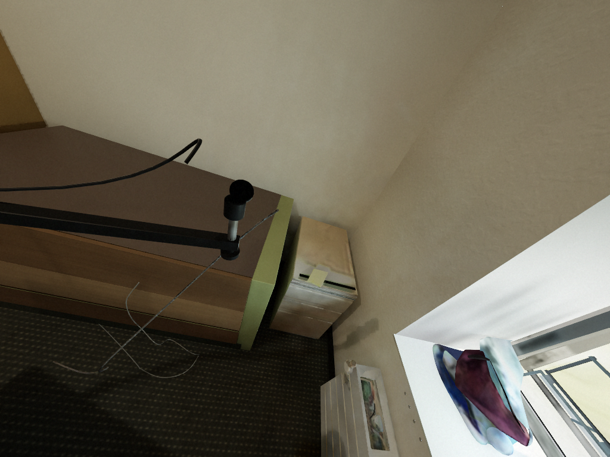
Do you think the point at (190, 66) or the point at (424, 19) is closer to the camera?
The point at (424, 19)
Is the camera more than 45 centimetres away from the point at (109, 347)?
Yes
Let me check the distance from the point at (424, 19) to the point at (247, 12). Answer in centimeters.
77.9 centimetres
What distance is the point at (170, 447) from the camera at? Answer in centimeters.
82.9 centimetres
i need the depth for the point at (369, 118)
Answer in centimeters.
101.5 centimetres
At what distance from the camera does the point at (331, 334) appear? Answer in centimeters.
138.7 centimetres
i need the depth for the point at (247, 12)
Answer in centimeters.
79.9 centimetres
